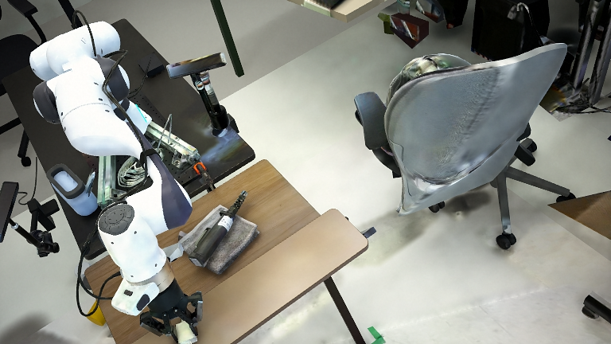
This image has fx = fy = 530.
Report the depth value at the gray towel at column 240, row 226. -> Approx. 1.49 metres
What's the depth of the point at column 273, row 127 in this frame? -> Approx. 2.84 metres
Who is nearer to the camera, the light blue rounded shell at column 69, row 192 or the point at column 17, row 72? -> The light blue rounded shell at column 69, row 192
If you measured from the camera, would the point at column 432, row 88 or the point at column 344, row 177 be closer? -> The point at column 432, row 88
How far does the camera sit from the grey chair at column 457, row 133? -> Approx. 1.62 metres
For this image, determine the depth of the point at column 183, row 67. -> Approx. 1.57 metres
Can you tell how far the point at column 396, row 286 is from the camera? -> Approx. 2.09 metres
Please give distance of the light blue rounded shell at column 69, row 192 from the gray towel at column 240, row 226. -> Approx. 0.53 metres
